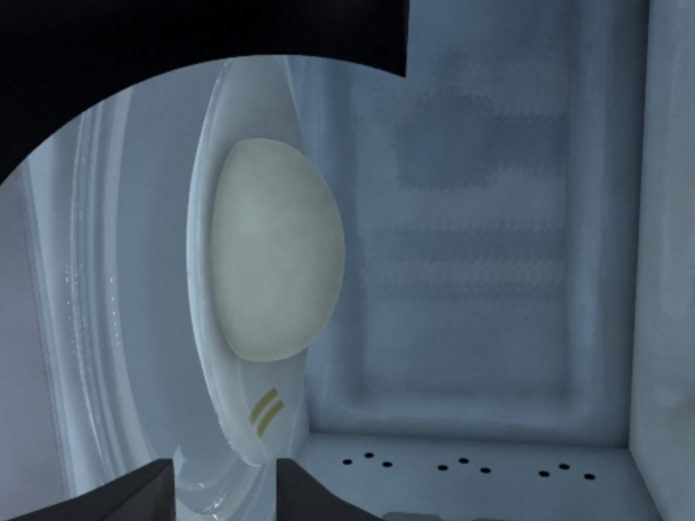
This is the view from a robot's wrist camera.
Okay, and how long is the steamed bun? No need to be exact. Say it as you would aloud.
Three inches.
